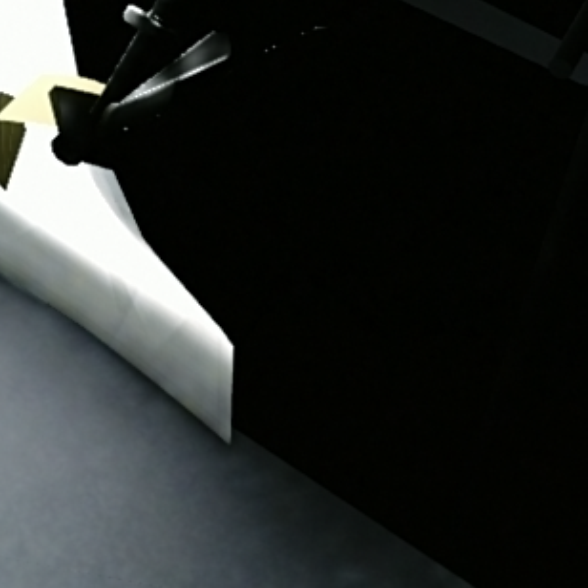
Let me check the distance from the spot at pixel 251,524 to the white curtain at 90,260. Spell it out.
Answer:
two hundred twenty-three millimetres
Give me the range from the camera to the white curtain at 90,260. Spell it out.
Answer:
one thousand forty-nine millimetres
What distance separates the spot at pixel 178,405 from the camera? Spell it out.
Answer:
one thousand one hundred four millimetres
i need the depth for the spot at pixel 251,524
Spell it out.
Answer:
one thousand forty-seven millimetres
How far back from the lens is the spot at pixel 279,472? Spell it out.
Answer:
one thousand seventy-six millimetres
